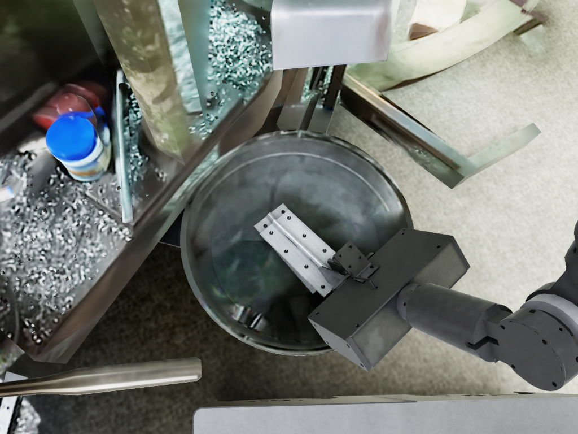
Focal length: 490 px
The distance of the grey metal hinge @ <317, 255> from the metal handle @ <123, 380> is about 0.298 metres.
The estimated depth of the metal handle @ <123, 380> from the camera is 0.457 metres.
The distance of the pale blue-grey rod @ <125, 157> from the point at <158, 174> is about 0.041 metres.
As far as I can tell, the pale blue-grey rod @ <125, 157> is 0.553 metres from the camera.
